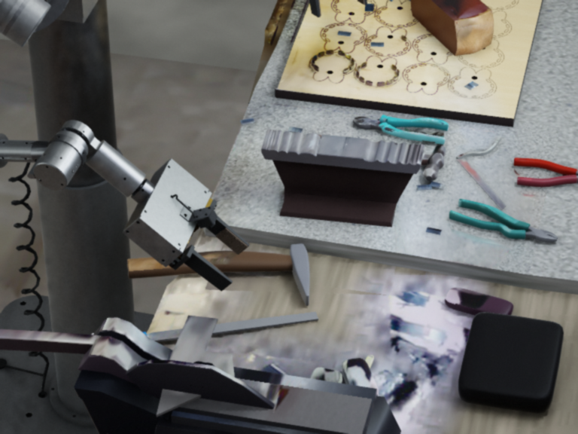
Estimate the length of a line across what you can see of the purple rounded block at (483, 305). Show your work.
Actual size ≈ 10.4 cm
Endpoints: (446, 296), (511, 313)
Apparent size = √((511 - 446)² + (313 - 296)²) = 67 px
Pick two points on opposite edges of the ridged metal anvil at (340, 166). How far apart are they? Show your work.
Actual size ≈ 13.6 cm
Endpoints: (335, 221), (344, 136)
Apparent size = √((344 - 335)² + (221 - 136)²) = 85 px
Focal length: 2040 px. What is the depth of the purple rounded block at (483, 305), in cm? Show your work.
Distance = focal length × actual size / apparent size = 2040 × 10.4 / 67 = 316.7 cm
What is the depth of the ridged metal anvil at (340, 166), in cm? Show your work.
Distance = focal length × actual size / apparent size = 2040 × 13.6 / 85 = 326.4 cm
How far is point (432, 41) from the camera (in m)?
3.629
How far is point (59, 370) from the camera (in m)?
3.853
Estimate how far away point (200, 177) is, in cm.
496.4
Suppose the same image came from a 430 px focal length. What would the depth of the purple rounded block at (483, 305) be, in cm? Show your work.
Distance = focal length × actual size / apparent size = 430 × 10.4 / 67 = 66.7 cm
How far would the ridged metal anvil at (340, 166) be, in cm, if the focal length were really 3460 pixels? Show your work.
Distance = focal length × actual size / apparent size = 3460 × 13.6 / 85 = 553.6 cm
